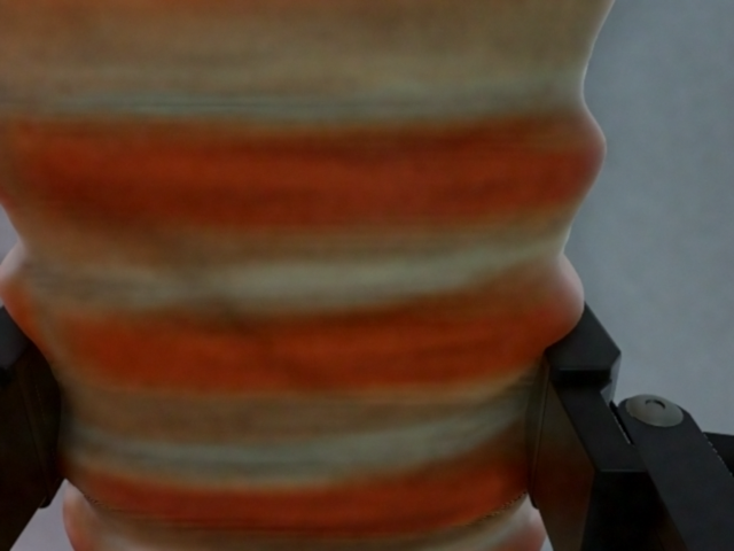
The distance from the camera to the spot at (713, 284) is 122 millimetres.
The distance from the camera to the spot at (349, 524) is 63 millimetres.
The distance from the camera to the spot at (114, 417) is 63 millimetres.
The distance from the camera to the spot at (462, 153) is 50 millimetres.
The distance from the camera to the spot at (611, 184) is 114 millimetres.
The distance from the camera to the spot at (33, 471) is 62 millimetres.
